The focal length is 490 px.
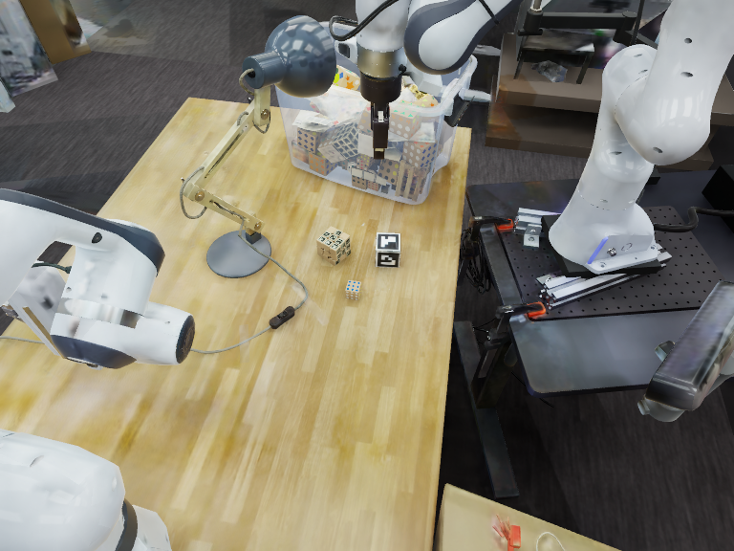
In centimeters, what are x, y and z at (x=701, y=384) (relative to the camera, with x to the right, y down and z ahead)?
(29.0, 9.4, 42.2)

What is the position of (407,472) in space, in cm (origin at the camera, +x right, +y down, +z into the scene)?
(6.9, 33.4, 82.8)

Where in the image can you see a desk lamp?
(282,62)

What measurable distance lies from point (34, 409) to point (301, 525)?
543 millimetres

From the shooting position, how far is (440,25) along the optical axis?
2.177 feet

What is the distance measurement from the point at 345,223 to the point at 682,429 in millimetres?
1353

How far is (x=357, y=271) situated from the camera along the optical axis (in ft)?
3.648

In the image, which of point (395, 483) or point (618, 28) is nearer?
point (395, 483)

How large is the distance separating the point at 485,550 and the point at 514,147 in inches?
89.54

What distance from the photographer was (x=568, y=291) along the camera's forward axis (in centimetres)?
100.0

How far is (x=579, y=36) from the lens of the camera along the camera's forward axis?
7.781 feet

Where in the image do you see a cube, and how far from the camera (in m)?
(332,250), 1.083 m

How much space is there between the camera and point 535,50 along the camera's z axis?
230.5 cm

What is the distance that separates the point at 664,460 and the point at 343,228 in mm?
1292

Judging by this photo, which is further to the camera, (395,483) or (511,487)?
(511,487)

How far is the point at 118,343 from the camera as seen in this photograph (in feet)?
1.923

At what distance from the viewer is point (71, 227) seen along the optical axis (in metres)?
0.497

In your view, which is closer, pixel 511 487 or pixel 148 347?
pixel 148 347

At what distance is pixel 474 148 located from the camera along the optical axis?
2621mm
